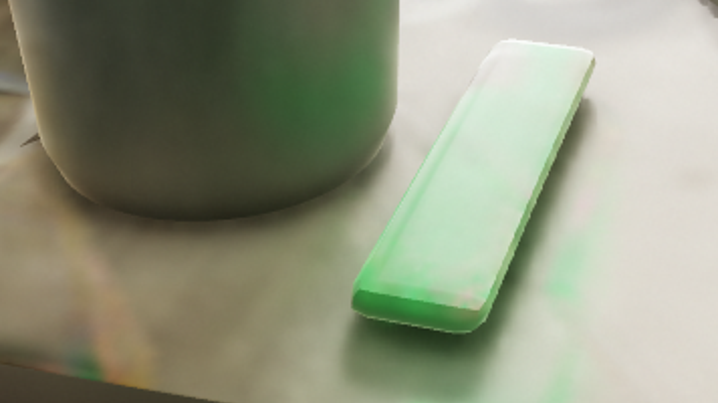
From this vantage point, how far off is the pale green bar at pixel [489, 152]?
Answer: 20.8 cm.
Give me the range from the camera to the spot at [150, 168].
Answer: 20.5 cm.
how far is the spot at [150, 168] from the pale green bar at pixel [489, 152] in real life
Answer: 4.8 cm.
